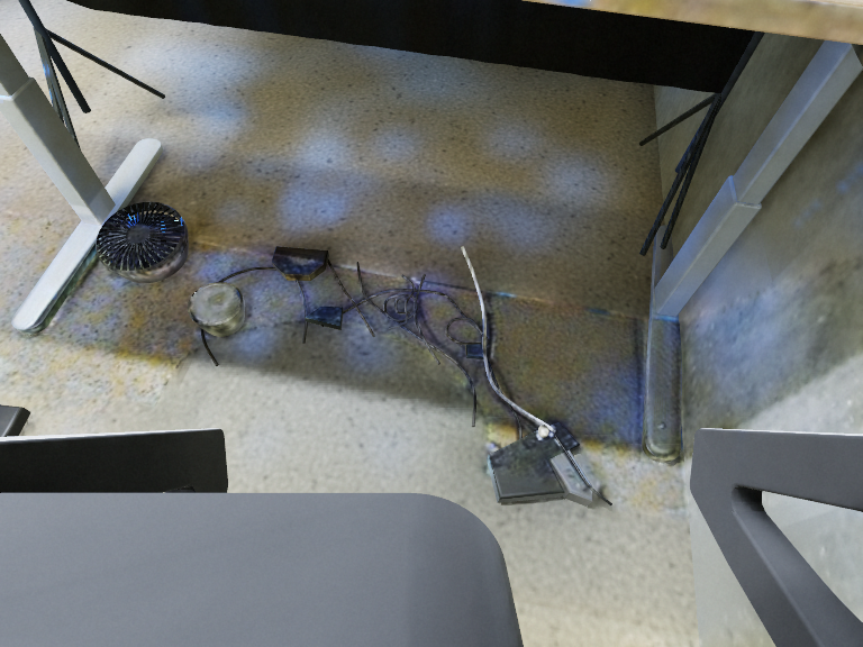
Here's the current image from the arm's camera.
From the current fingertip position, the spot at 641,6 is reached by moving 14.3cm to the right, 19.9cm up and 30.1cm forward.
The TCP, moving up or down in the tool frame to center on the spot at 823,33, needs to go 17.8cm up.
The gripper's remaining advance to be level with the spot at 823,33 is 28.9cm.
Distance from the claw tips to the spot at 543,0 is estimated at 38.1cm.
